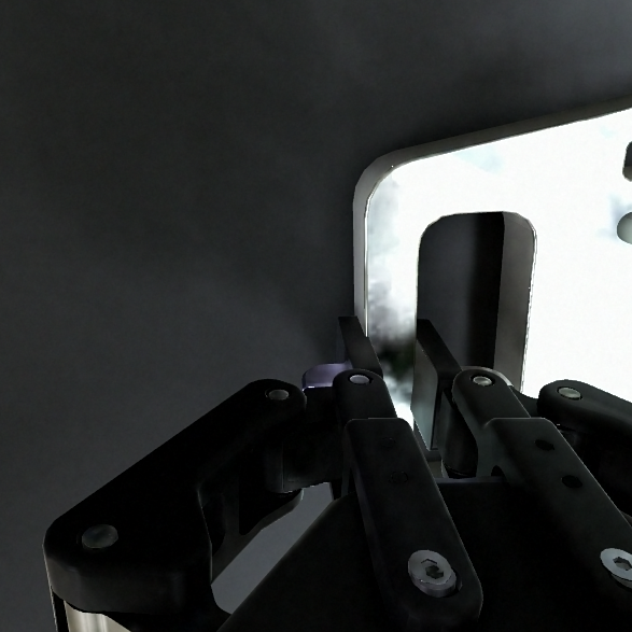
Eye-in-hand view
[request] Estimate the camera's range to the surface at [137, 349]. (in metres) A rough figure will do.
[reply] 0.18 metres
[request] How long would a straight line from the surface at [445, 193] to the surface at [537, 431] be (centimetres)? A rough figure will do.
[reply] 6 centimetres
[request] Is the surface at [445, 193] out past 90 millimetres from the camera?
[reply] yes
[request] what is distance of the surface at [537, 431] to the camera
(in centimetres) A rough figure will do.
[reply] 10 centimetres
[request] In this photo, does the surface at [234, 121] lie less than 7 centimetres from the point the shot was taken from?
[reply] no
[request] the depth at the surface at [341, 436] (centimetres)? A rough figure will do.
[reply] 11 centimetres
